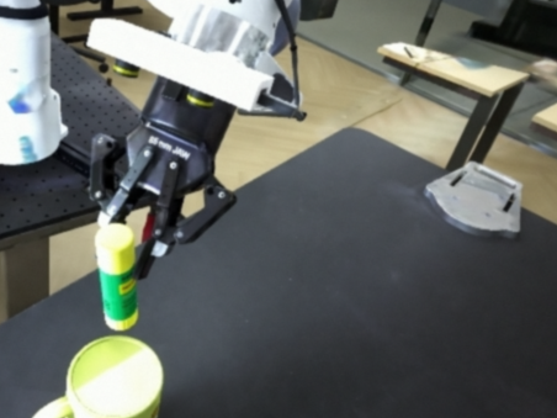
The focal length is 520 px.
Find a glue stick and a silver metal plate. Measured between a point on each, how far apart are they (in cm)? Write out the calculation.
Glue stick: pixel (115, 305), depth ≈ 45.2 cm
Silver metal plate: pixel (487, 194), depth ≈ 112.8 cm
Gap in the image plane ≈ 68.2 cm
Depth gap = 112.8 - 45.2 = 67.6 cm
Distance = sqrt(gap in the image plane^2 + depth gap^2) = sqrt(68.2^2 + 67.6^2) = 96.0 cm
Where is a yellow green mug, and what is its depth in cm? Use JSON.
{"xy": [99, 405], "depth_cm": 43.5}
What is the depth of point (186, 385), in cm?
65.0
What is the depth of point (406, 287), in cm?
86.4
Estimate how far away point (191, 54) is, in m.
0.353
